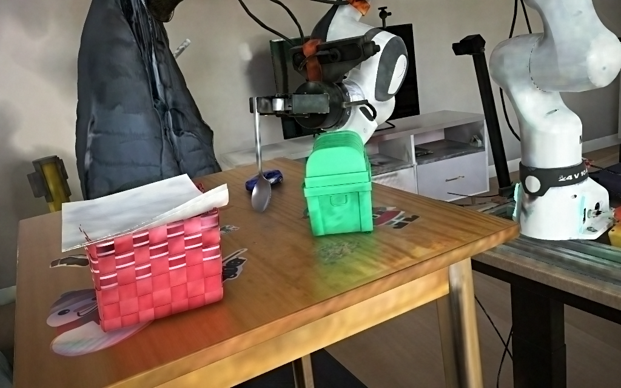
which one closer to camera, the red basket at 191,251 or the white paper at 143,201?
The red basket
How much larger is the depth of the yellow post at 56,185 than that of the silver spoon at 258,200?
About 83.5 cm
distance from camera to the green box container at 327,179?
About 57.9 cm
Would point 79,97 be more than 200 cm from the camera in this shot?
Nope
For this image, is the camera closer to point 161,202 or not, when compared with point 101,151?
Yep
